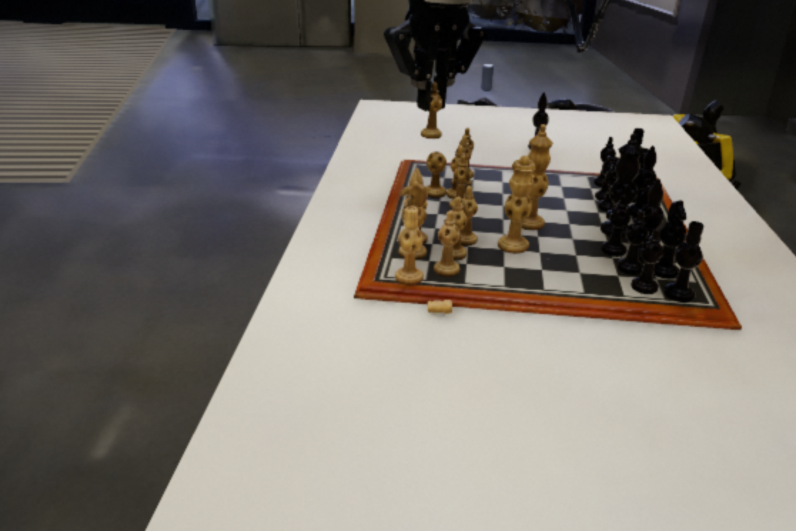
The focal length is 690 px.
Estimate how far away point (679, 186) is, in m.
0.990
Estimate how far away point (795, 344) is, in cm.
64.8
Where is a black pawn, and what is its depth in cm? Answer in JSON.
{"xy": [611, 249], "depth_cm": 76.1}
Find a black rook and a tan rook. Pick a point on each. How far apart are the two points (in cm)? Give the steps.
Black rook: at (678, 290), depth ≈ 68.3 cm
Tan rook: at (414, 237), depth ≈ 66.7 cm
Gap across the image ≈ 26.5 cm
Depth gap = 68.3 - 66.7 = 1.6 cm
Total distance = √(gap across the image² + depth gap²) = √(26.5² + 1.6²) = 26.5 cm
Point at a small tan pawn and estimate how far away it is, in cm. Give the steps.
Position in the image: (441, 269)
Opposite edges: (446, 212), (446, 276)
Size in pixels = 276 - 212 = 64 px
Actual size ≈ 6.6 cm
Depth = focal length · actual size / size in pixels = 690 · 6.6 / 64 = 71.2 cm
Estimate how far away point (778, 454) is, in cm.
51.8
